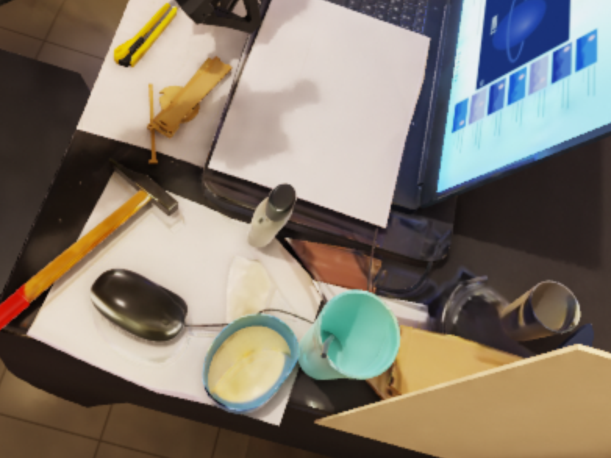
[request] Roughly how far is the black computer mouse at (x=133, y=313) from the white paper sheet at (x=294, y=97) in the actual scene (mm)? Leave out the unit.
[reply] 331
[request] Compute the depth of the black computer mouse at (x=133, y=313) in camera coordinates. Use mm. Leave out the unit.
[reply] 553
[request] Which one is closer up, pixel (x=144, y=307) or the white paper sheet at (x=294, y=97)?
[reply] pixel (x=144, y=307)
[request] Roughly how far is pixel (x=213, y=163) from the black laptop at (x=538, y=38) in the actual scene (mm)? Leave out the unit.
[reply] 377
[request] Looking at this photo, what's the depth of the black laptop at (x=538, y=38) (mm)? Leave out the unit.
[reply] 671
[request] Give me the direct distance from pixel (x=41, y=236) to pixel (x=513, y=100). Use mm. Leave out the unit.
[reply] 525
